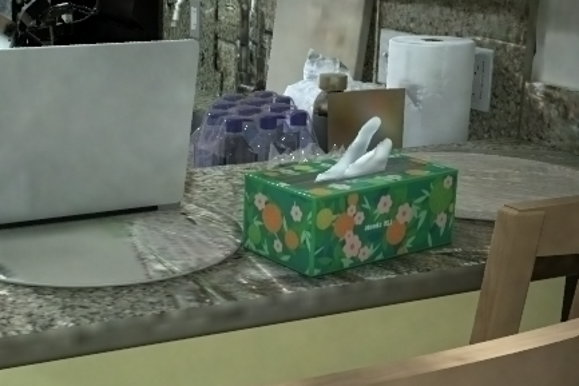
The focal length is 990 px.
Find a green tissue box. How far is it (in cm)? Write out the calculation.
Location: (345, 226)
Edge pixels: (243, 231), (455, 195)
Size in the image = √((455 - 243)² + (231 - 195)²) = 215 px
Real size ≈ 25.4 cm
Depth = focal length × real size / size in the image = 990 × 25.4 / 215 = 117.0 cm
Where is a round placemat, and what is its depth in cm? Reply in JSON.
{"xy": [88, 245], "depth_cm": 116.2}
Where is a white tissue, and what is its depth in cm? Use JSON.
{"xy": [360, 163], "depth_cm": 114.5}
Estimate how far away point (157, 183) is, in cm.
127.1
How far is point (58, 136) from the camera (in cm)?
118.4
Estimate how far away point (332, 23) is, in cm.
221.1
